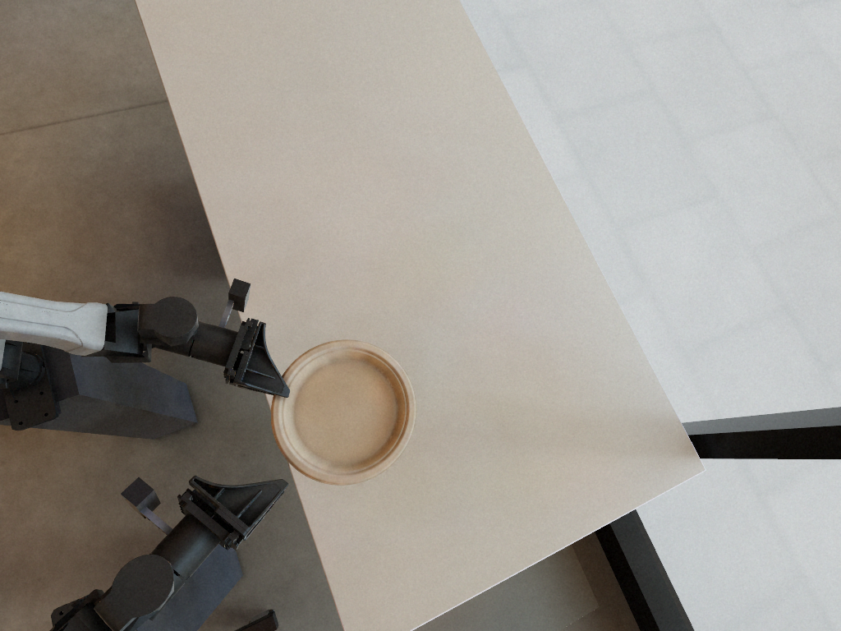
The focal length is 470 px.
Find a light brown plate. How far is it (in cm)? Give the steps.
Pixel: (370, 394)
Edges: (291, 464), (396, 359)
Size in the image = sqrt((396 - 291)^2 + (464 - 359)^2) = 148 px
Real size ≈ 22.7 cm
Distance from the camera = focal length * real size / size in the image = 470 * 22.7 / 148 = 72.1 cm
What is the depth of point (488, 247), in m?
1.072
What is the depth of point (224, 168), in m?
1.022
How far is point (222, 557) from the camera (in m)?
1.322
